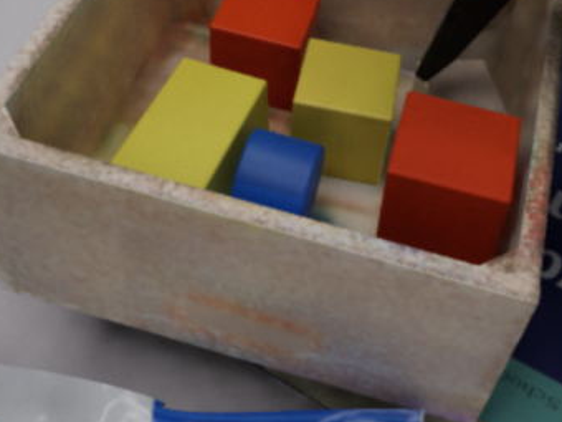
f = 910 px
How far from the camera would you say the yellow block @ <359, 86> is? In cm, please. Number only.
26.6
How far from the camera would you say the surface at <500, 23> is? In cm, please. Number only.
28.9
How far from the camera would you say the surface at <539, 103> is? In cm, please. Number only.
22.7
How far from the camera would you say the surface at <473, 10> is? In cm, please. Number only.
22.5
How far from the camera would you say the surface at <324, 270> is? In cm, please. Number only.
20.1
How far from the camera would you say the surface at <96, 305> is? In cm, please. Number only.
24.3
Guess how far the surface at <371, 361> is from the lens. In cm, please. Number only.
22.4
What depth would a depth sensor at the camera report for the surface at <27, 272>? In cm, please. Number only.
24.1
